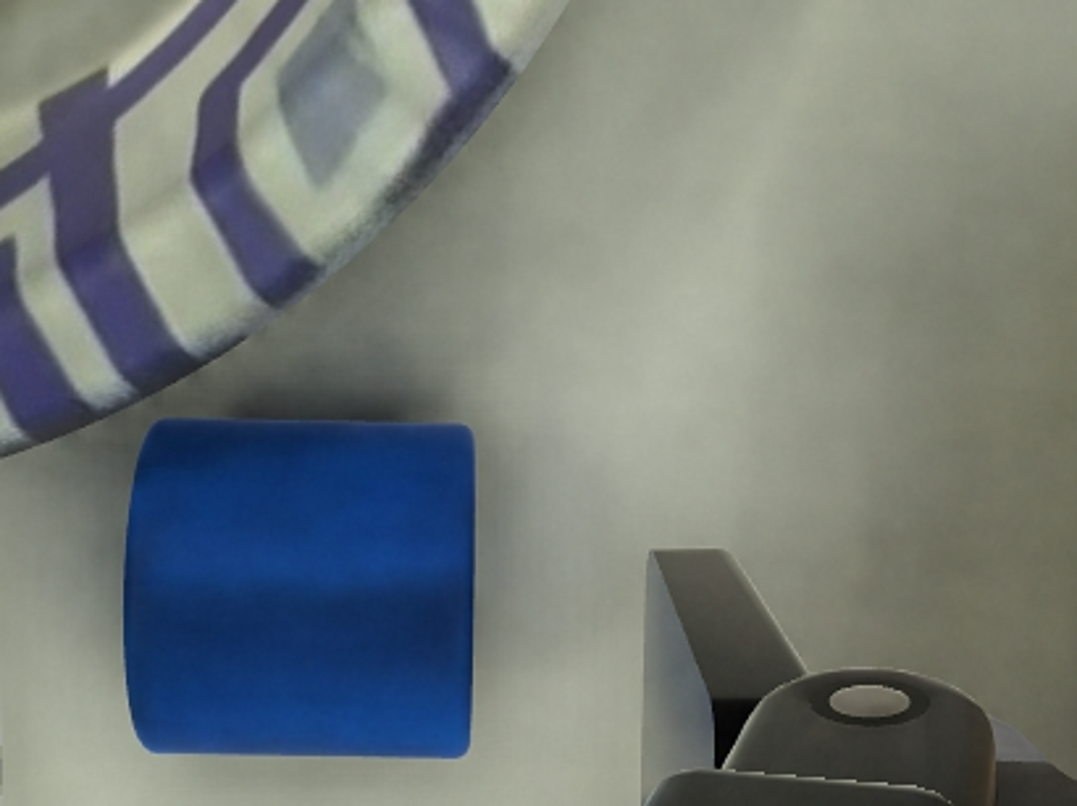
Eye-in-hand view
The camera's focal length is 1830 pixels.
The real-world width of the blue block at 242,578 is close to 0.028 metres.
